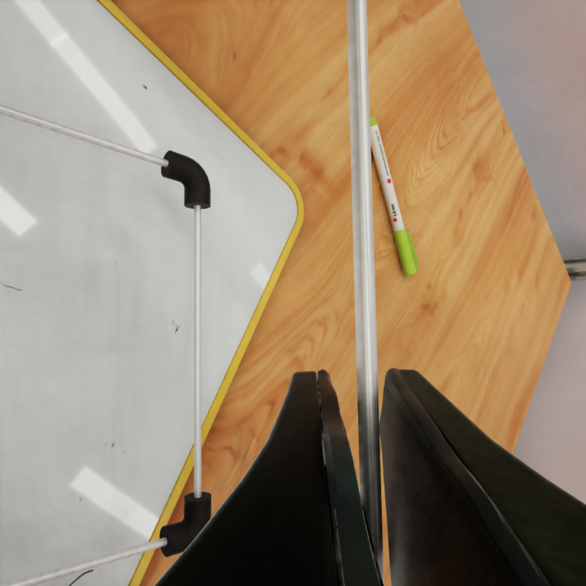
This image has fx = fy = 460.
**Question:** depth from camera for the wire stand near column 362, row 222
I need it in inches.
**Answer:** 2.7 inches.

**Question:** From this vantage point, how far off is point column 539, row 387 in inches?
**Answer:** 24.3 inches.

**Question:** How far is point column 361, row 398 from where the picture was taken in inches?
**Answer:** 2.7 inches.

